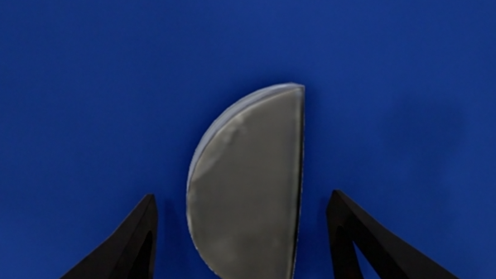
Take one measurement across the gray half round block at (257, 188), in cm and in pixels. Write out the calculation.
Actual size ≈ 4.7 cm
Opposite edges: (187, 184), (301, 192)
Size in the image = √((301 − 187)² + (192 − 184)²) = 114 px
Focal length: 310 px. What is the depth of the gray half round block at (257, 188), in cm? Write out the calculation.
Distance = focal length × actual size ÷ size in the image = 310 × 4.7 ÷ 114 = 12.8 cm
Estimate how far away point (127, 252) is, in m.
0.088
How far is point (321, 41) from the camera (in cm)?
12.9
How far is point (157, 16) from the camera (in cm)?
12.3
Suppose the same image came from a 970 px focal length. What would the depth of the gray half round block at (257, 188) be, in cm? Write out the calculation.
Distance = focal length × actual size ÷ size in the image = 970 × 4.7 ÷ 114 = 40.0 cm
